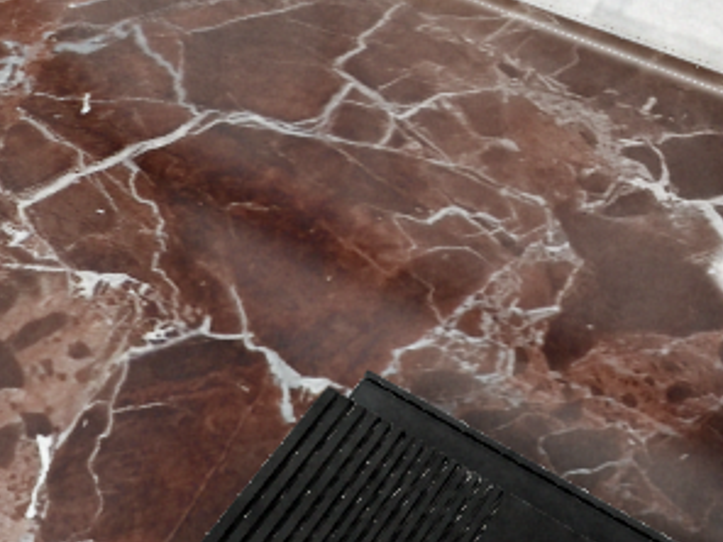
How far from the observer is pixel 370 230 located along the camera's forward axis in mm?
265

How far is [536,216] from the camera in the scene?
255 mm

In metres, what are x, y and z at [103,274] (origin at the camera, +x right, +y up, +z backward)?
(-0.090, -0.004, -0.273)

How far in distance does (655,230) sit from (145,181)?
20.1 centimetres

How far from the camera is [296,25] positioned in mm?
344

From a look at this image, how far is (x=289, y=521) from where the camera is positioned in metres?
0.150

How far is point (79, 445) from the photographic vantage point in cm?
23.2

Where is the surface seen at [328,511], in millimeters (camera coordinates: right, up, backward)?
(-7, -54, -150)

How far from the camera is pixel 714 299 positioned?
220 millimetres

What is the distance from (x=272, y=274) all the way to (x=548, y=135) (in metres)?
0.125

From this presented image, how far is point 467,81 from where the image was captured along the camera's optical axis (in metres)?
0.305

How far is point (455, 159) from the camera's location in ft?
0.915

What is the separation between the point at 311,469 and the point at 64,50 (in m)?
0.271

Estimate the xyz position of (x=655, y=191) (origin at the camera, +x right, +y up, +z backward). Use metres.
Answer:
(0.116, 0.031, -0.253)

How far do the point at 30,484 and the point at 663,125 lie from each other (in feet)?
0.866

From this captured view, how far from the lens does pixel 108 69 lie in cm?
34.3

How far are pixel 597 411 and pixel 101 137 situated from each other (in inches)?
9.15
